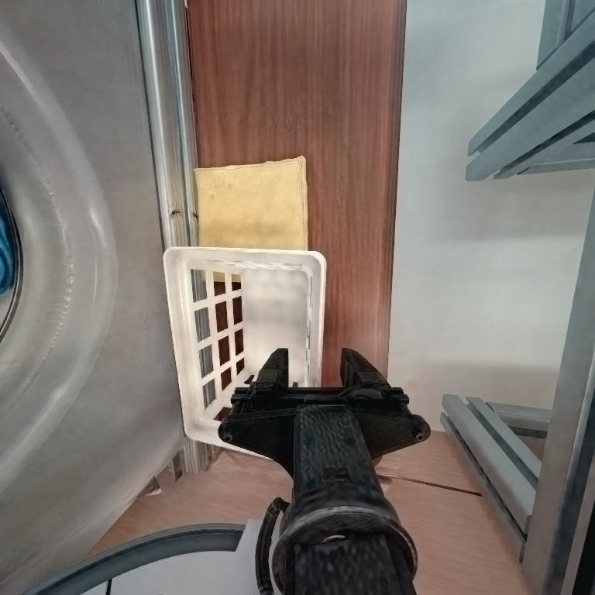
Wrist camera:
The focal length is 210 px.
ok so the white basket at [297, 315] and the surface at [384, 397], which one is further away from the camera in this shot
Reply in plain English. Between the white basket at [297, 315] and the surface at [384, 397], the object deeper in the scene is the white basket at [297, 315].
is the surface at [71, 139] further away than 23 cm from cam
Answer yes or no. no
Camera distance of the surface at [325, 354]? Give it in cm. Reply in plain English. The surface at [325, 354] sits 19.6 cm from the camera.
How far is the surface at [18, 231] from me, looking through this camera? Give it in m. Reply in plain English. The estimated depth of the surface at [18, 231] from the camera is 0.123 m.
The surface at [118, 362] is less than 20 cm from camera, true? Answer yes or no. yes
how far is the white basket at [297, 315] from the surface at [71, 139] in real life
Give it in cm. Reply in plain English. Between the surface at [71, 139] and the white basket at [297, 315], the distance is 17.7 cm.
